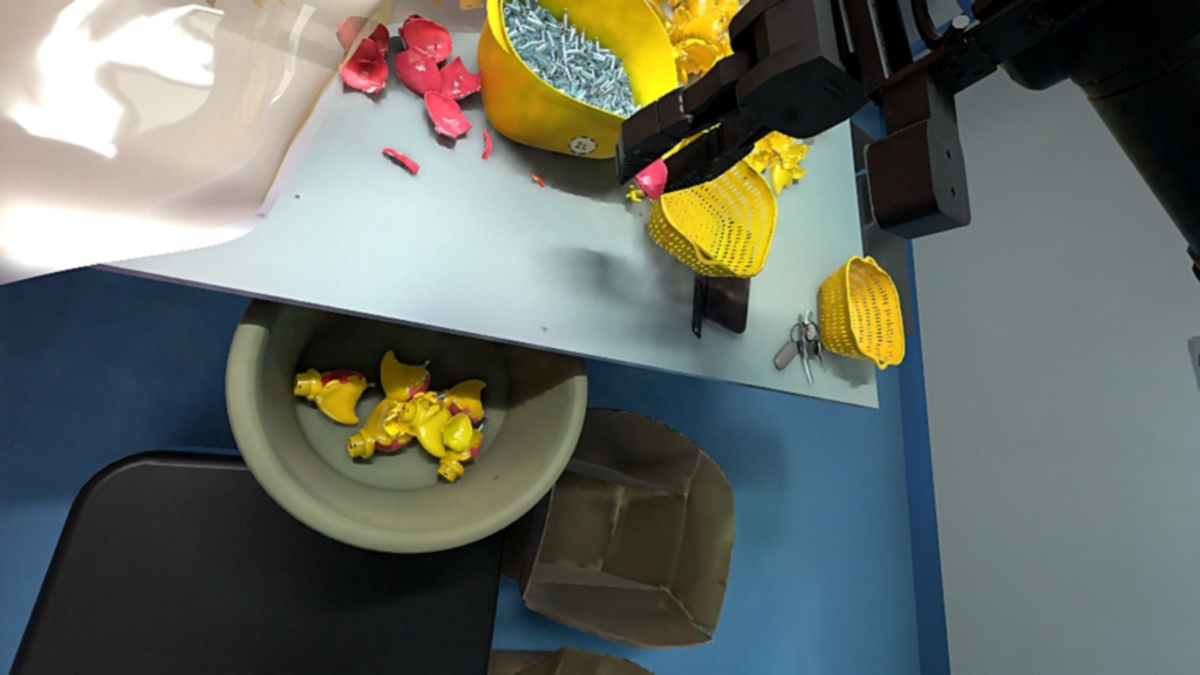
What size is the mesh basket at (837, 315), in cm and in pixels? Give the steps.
Actual size ≈ 16.9 cm
Edge pixels: (856, 255), (864, 359)
Apparent size = sqrt((864 - 856)^2 + (359 - 255)^2) = 104 px
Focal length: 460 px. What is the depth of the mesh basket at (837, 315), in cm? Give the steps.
Depth = focal length * actual size / apparent size = 460 * 16.9 / 104 = 74.7 cm
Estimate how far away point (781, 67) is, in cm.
25.0
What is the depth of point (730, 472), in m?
1.651
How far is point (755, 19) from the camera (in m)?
0.264
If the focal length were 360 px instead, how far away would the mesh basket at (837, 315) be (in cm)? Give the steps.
Depth = focal length * actual size / apparent size = 360 * 16.9 / 104 = 58.5 cm
